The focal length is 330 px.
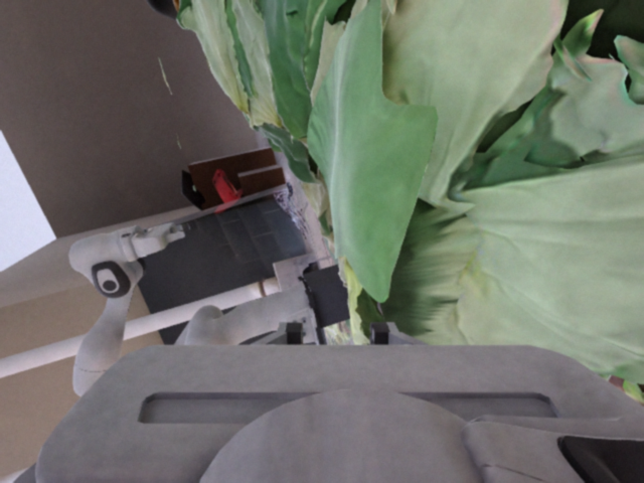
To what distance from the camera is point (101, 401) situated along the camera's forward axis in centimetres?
11.3

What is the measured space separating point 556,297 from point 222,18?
0.875 metres

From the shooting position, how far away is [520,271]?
300 mm

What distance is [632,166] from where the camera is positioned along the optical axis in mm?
216

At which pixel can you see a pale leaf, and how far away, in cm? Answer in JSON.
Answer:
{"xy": [256, 39], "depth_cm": 72.2}

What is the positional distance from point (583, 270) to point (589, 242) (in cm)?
2.3

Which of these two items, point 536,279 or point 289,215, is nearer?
point 536,279

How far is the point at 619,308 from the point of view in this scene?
256mm

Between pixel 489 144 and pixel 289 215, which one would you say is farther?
pixel 289 215

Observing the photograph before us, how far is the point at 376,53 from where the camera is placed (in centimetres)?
29.4

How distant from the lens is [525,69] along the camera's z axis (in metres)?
0.225

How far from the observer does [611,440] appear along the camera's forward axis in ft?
0.251

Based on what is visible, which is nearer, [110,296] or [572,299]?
[572,299]

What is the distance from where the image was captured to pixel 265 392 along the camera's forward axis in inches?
4.69

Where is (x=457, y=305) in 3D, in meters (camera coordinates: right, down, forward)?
(0.154, 0.073, 0.371)

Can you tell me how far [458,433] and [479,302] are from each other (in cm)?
31.4

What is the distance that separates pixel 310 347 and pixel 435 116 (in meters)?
0.165

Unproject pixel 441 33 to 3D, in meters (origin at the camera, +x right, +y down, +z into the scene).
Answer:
(0.099, -0.173, 0.271)
